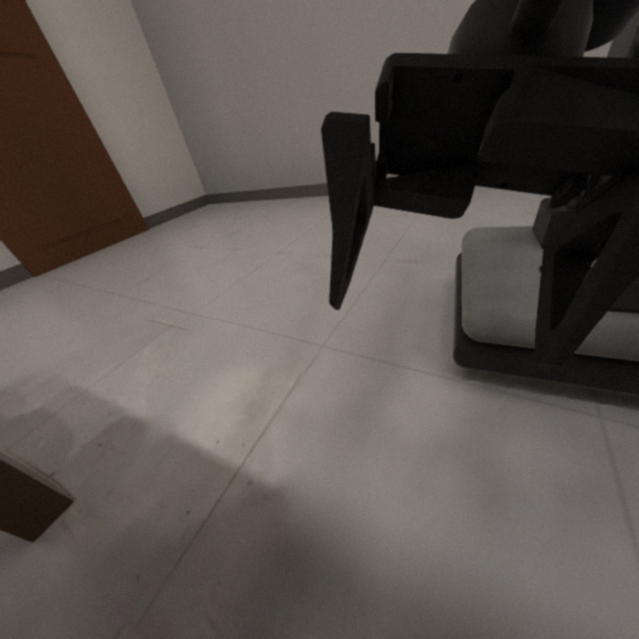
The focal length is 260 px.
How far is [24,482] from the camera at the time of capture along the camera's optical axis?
1.473 ft

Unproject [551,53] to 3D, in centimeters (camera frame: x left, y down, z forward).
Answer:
(-8.6, -9.9, 9.8)

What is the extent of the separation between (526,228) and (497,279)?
30.7cm

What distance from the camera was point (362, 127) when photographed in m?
0.104

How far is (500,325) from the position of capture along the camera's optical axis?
1.574ft

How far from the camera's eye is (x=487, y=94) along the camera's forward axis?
105 mm

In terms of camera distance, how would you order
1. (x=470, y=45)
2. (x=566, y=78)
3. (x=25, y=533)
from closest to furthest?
1. (x=566, y=78)
2. (x=470, y=45)
3. (x=25, y=533)

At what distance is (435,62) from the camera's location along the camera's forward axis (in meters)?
0.102

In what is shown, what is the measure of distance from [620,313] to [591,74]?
52.2 centimetres

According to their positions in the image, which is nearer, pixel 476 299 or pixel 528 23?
pixel 528 23

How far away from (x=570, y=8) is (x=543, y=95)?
46 mm

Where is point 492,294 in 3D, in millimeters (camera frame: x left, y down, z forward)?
(-338, -50, 516)

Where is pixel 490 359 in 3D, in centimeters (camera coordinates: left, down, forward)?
(-33.7, 8.0, 52.0)

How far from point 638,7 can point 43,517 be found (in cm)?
90.0

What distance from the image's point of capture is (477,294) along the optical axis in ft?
1.744

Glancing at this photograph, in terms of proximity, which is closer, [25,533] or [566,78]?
[566,78]

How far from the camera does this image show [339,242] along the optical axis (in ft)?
0.382

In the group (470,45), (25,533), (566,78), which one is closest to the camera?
(566,78)

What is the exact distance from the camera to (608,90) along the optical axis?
8.8 cm

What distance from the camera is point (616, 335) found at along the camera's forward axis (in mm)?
418

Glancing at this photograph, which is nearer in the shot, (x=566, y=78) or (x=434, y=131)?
(x=566, y=78)

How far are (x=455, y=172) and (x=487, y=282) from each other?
496mm

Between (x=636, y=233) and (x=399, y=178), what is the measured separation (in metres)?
0.098
